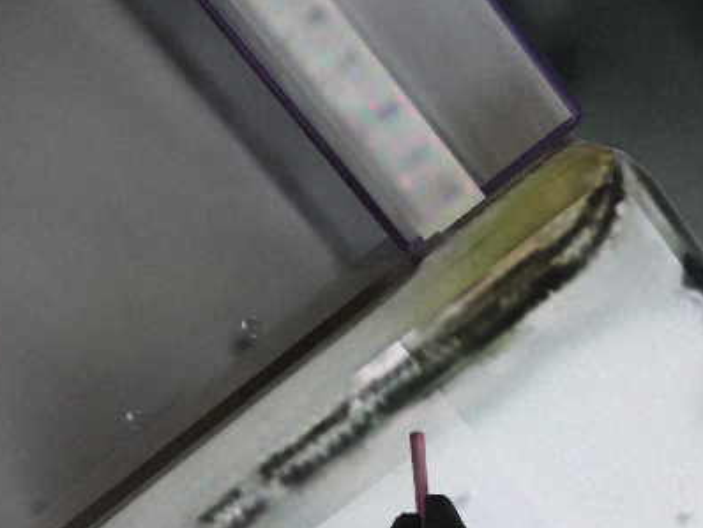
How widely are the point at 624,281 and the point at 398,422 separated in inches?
1.70

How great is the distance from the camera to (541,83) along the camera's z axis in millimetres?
139

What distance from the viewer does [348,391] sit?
0.13 m

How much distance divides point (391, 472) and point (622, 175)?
0.202 feet

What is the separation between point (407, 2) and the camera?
0.14 m

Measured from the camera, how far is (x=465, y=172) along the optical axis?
143 mm

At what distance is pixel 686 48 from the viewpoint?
3.029 feet

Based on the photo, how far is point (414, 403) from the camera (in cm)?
13.2

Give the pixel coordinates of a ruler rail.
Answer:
(357, 41)

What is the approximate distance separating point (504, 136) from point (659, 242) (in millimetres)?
34

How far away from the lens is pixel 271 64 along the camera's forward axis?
0.14 m

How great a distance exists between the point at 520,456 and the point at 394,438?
0.83 inches

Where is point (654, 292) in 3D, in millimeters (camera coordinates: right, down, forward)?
(48, 4, 124)

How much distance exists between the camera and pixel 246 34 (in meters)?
0.14

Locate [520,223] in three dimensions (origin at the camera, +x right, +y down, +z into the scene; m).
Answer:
(0.026, -0.006, 0.125)
